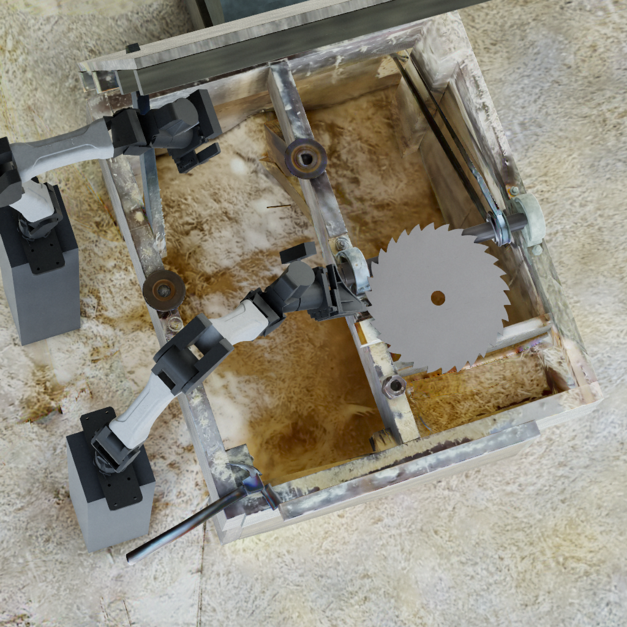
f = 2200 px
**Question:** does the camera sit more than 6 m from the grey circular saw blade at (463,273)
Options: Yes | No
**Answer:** No

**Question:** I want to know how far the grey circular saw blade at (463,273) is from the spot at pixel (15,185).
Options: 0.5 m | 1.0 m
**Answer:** 1.0 m

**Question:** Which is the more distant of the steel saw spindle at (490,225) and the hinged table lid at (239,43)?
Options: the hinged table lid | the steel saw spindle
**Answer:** the steel saw spindle

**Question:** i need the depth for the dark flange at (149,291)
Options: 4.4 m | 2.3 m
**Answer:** 4.4 m

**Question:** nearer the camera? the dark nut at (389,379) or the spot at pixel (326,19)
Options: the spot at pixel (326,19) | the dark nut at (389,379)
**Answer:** the spot at pixel (326,19)

